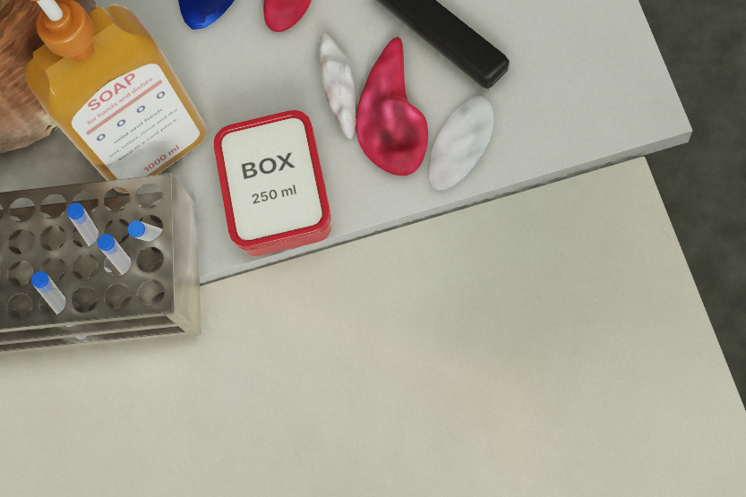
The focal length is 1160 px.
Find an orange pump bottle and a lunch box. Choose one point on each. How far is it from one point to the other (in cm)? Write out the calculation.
Orange pump bottle: pixel (92, 68), depth ≈ 83.8 cm
Lunch box: pixel (283, 209), depth ≈ 94.1 cm
Difference in the image plane ≈ 16.7 cm
Depth difference = 94.1 - 83.8 = 10.3 cm
Straight-line distance = √(difference in the image plane² + depth difference²) = √(16.7² + 10.3²) = 19.6 cm
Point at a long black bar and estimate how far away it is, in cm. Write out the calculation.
Location: (414, 3)
Opposite edges: (428, 43), (452, 13)
Span in pixels = √((452 - 428)² + (43 - 13)²) = 38 px
Actual span ≈ 3.3 cm
Distance = focal length × actual span / span in pixels = 1160 × 3.3 / 38 = 100.7 cm
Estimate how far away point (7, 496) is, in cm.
93.7
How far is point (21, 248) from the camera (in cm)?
94.4
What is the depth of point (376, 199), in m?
0.97
